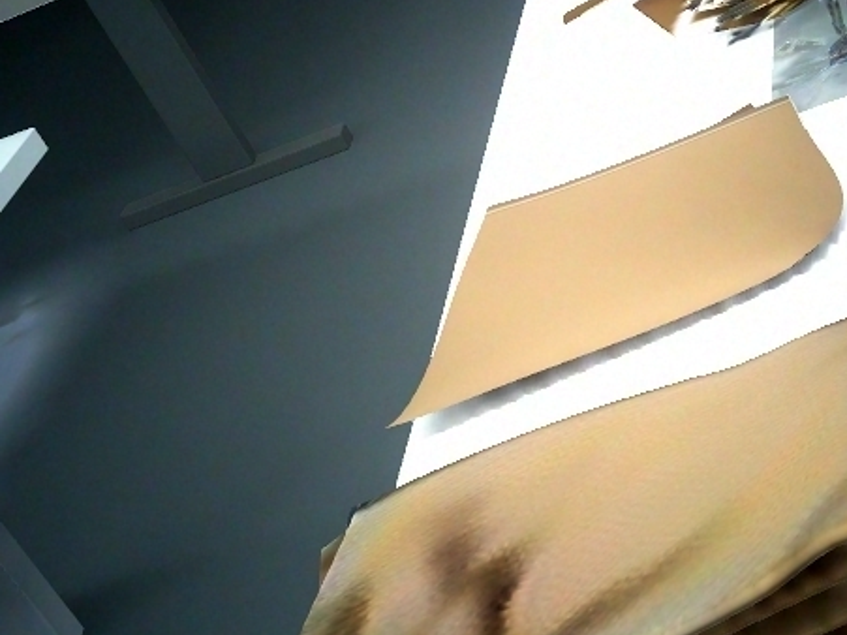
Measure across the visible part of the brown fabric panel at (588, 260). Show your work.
Actual size ≈ 32.8 cm
Edges: (447, 316), (830, 165)
Apparent size = √((830 - 447)² + (316 - 165)²) = 412 px
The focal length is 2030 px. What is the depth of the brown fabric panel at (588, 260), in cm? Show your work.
Depth = focal length · actual size / apparent size = 2030 · 32.8 / 412 = 161.6 cm
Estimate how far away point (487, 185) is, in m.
1.843
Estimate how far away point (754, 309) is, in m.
1.478
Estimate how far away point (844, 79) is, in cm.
170.6
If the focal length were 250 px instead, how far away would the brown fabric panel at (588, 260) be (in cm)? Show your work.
Depth = focal length · actual size / apparent size = 250 · 32.8 / 412 = 19.9 cm
